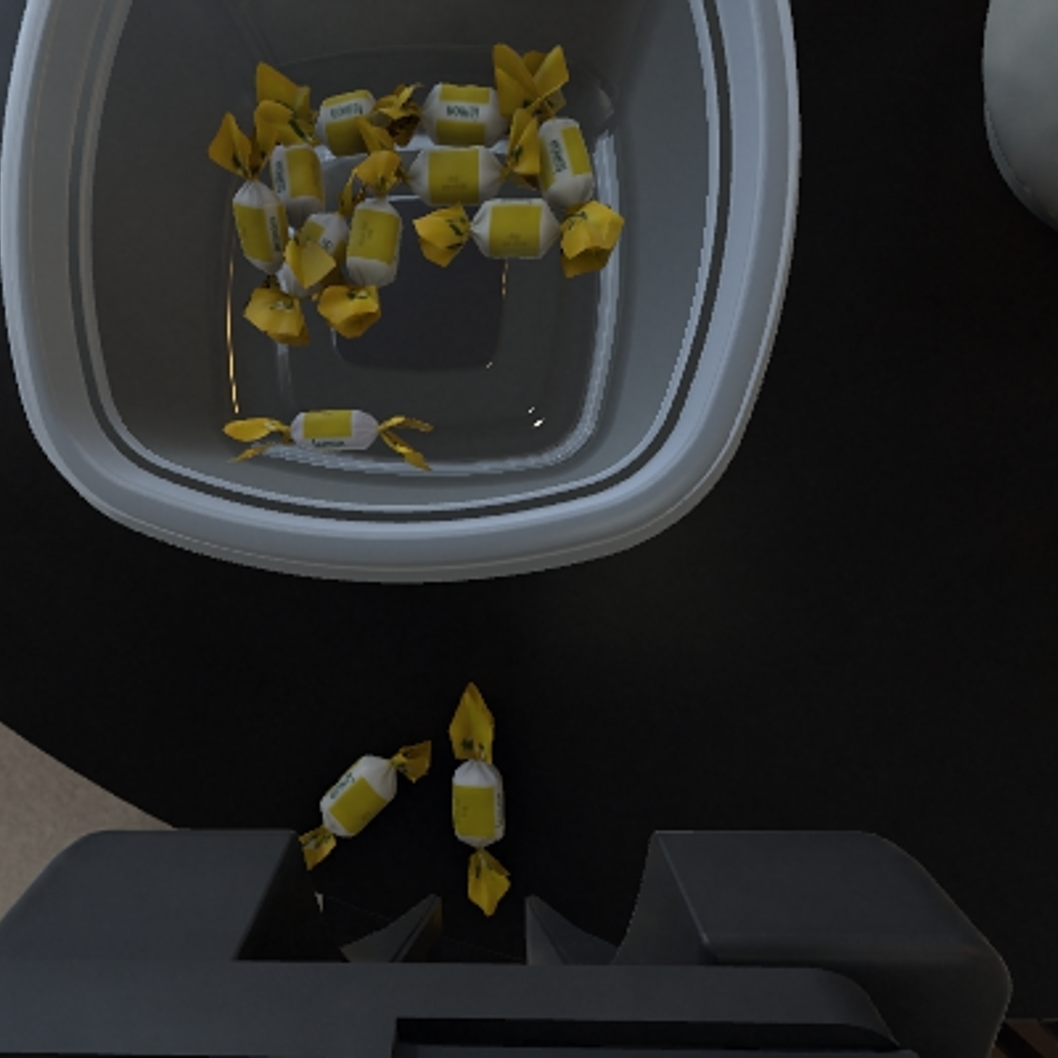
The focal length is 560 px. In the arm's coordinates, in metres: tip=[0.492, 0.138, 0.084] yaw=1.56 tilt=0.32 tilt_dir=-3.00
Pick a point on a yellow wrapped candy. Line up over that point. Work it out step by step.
Yellow wrapped candy: at (308, 424)
Spot straight below the gripper: (489, 833)
Gap right in the picture ≈ -0.049 m
Gap up in the picture ≈ 0.126 m
Picture right, in the arm's axes = (cos(yaw), sin(yaw)) = (cos(1.56), sin(1.56)) = (0.011, 1.000)
Picture up, in the arm's axes = (-sin(yaw), cos(yaw)) = (-1.000, 0.011)
Move = gap right × picture right + gap up × picture up = -0.049 × (0.011, 1.000) + 0.126 × (-1.000, 0.011) = (-0.127, -0.048) m
New position = tip + move = (0.492, 0.138) + (-0.127, -0.048) = (0.365, 0.090) m
Length of the move = √((-0.127)² + (-0.048)²) = 0.136 m
Lined up before the move (within 0.02 m)? 0.136 ≥ 0.02, so no
